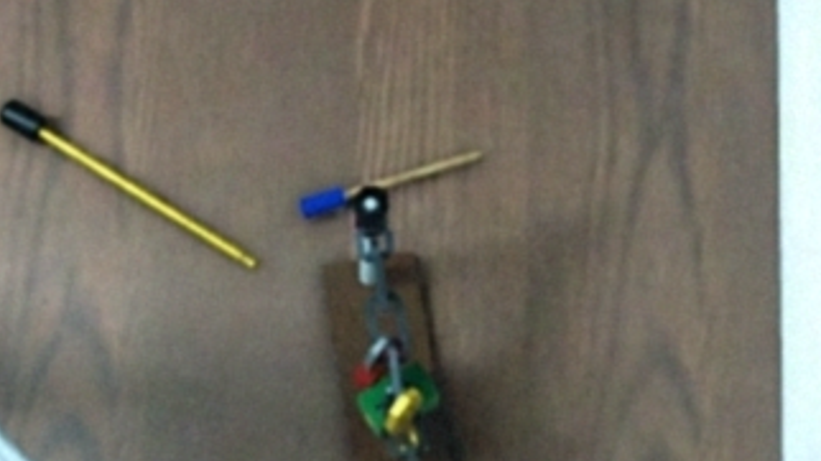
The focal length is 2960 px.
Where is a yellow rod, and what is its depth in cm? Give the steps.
Position in the image: (24, 128)
Edges: (2, 107), (257, 266)
Size in the image = sqrt((257 - 2)^2 + (266 - 107)^2) = 301 px
Real size: about 24.2 cm
Depth = focal length * real size / size in the image = 2960 * 24.2 / 301 = 238.0 cm
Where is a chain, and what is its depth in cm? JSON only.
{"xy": [381, 222], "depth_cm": 221.9}
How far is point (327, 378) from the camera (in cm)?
237.9
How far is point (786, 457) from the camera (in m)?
2.381
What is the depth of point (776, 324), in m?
2.428
